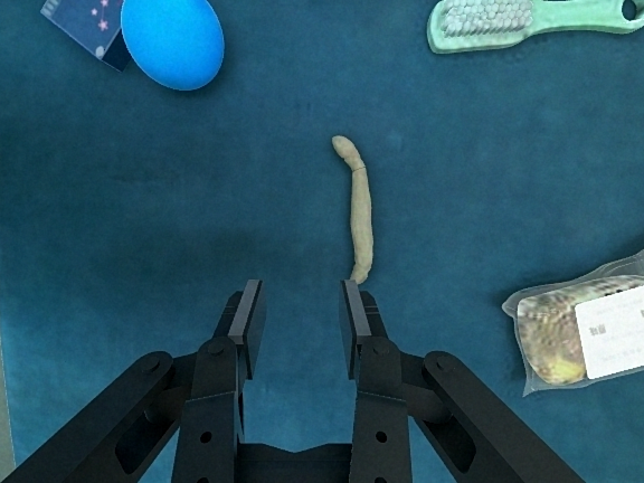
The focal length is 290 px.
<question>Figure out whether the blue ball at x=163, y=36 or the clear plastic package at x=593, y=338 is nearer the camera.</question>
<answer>The blue ball</answer>
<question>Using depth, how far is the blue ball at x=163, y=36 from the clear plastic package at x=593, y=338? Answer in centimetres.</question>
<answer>37.4 cm</answer>
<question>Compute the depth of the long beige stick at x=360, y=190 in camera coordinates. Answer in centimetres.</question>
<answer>23.5 cm</answer>
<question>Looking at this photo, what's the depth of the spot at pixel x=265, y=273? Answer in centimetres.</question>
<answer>25.9 cm</answer>
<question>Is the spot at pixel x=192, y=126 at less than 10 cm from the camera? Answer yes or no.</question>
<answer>No</answer>
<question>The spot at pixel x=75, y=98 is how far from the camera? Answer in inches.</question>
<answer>8.9 in</answer>
